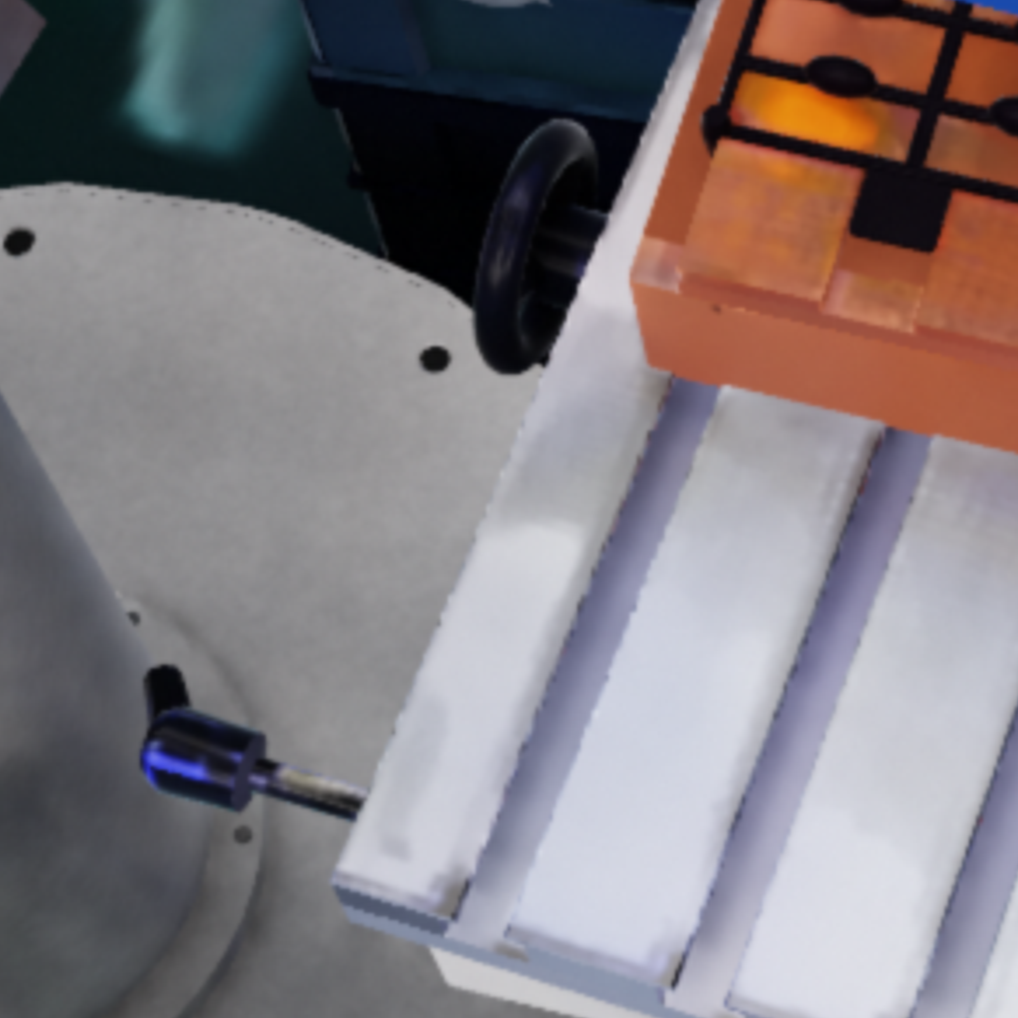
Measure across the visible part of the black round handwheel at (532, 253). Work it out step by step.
Physical span ≈ 4.4 cm
Endpoints: (486, 366), (583, 133)
Span in pixels = √((583 - 486)² + (366 - 133)²) = 252 px
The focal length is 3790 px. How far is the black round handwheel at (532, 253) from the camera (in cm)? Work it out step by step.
Depth = focal length × physical span / span in pixels = 3790 × 4.4 / 252 = 66.2 cm
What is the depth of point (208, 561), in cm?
131.9
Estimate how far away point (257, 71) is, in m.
1.719
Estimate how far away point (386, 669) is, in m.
1.301
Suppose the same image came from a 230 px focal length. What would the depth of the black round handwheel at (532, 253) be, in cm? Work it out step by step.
Depth = focal length × physical span / span in pixels = 230 × 4.4 / 252 = 4.0 cm
